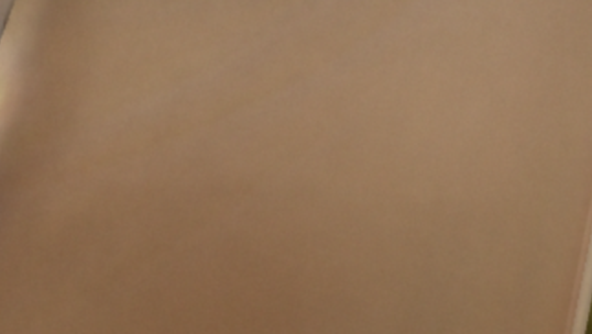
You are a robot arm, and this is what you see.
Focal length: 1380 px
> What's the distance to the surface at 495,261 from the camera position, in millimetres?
185 mm
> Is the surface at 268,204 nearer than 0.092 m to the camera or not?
no
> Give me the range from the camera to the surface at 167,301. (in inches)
8.1 in
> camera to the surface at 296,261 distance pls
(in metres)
0.199 m
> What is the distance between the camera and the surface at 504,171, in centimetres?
19.0 cm
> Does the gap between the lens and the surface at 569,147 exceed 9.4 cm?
yes
